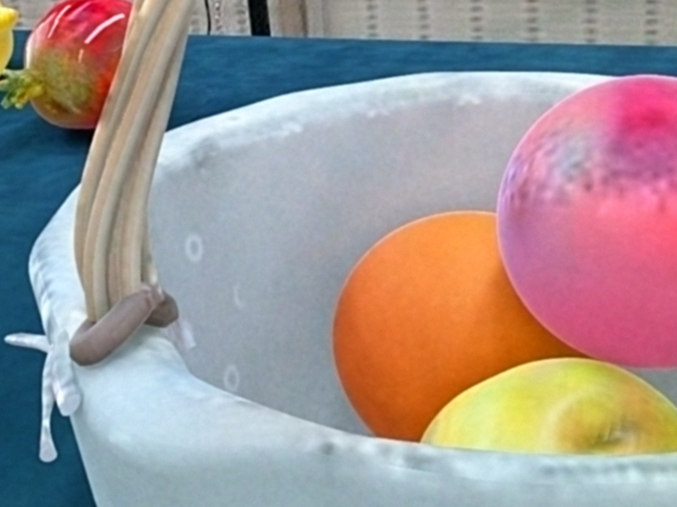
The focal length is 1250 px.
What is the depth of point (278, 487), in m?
0.222
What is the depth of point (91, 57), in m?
0.686
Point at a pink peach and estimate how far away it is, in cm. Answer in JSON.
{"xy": [613, 215], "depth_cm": 27.3}
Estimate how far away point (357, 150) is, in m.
0.391
